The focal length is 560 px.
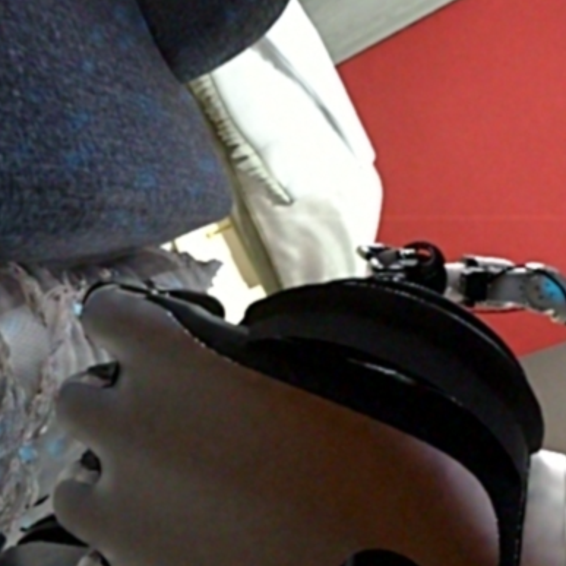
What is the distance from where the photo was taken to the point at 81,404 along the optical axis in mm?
113

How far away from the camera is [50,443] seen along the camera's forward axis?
0.352m

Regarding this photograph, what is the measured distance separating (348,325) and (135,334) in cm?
4.2

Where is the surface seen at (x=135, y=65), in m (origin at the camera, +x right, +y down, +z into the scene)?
(-0.148, -0.218, 0.528)

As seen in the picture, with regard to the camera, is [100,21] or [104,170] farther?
[100,21]

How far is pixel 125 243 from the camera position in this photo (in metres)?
0.498

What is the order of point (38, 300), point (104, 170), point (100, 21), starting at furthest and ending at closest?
point (100, 21) → point (104, 170) → point (38, 300)

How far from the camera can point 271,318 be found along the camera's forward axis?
3.98 inches

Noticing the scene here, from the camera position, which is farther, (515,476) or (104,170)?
(104,170)

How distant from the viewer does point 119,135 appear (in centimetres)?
43.9

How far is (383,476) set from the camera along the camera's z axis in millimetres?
84

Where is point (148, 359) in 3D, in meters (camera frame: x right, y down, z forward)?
(-0.026, 0.014, 0.105)

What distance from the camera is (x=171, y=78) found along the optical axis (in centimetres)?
63.3

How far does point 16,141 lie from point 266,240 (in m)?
1.215

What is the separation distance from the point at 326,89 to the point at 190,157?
1220 mm

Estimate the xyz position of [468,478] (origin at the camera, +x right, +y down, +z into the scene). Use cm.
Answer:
(2.5, 2.7, 8.2)

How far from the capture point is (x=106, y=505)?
111 mm

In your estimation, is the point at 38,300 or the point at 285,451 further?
the point at 38,300

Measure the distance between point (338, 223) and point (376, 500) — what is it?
1535 mm

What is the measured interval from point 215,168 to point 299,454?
2.013ft

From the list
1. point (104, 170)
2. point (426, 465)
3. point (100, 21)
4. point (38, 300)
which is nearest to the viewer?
point (426, 465)

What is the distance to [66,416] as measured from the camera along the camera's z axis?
0.115 metres

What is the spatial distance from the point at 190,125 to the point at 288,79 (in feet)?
3.386
